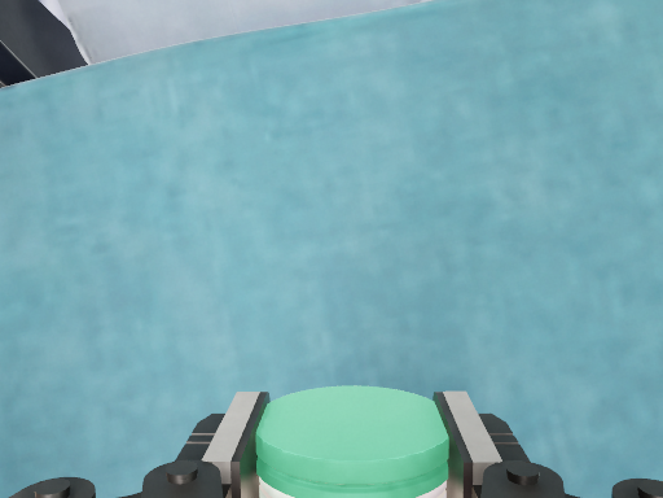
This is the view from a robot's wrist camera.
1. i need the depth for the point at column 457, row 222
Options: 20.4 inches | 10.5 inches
10.5 inches
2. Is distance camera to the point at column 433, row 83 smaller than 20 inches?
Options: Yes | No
Yes
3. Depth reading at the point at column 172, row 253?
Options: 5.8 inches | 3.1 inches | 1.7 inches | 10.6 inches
10.6 inches
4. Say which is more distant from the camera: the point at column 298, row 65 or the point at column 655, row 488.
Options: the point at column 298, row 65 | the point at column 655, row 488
the point at column 298, row 65
